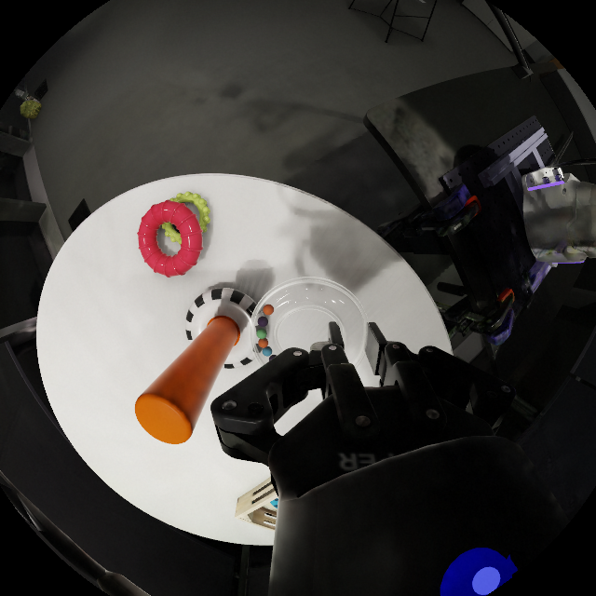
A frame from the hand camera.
The camera is separated from the red ring at [175, 263] by 0.26 m.
The offset in depth of the yellow-green ring at [185, 198] relative to the orange post at [192, 377] is 0.11 m.
For the spot at [440, 207] versus the spot at [453, 376], closer to the camera is the spot at [453, 376].
Of the spot at [395, 320] and the spot at [200, 344], the camera is closer to the spot at [200, 344].
Looking at the spot at [184, 376] and the spot at [170, 518], what sits nearer the lens is the spot at [184, 376].
Between the yellow-green ring at [185, 198] and the orange post at [192, 377], the distance is 0.22 m.
